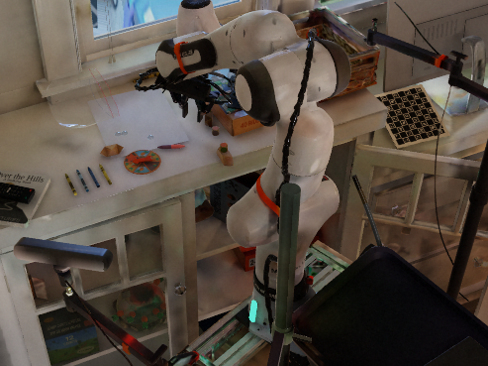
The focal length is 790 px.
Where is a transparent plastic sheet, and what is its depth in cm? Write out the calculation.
Position in the image: (69, 106)
Edges: (50, 109), (109, 88)
Apparent span = sqrt((109 - 50)**2 + (109 - 88)**2) = 63 px
True span ~ 17.5 cm
Depth = focal length * true span / apparent span = 790 * 17.5 / 63 = 219.4 cm
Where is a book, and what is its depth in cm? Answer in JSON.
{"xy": [4, 210], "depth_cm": 196.6}
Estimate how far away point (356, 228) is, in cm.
242.7
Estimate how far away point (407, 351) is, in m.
1.618
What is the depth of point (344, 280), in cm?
175.3
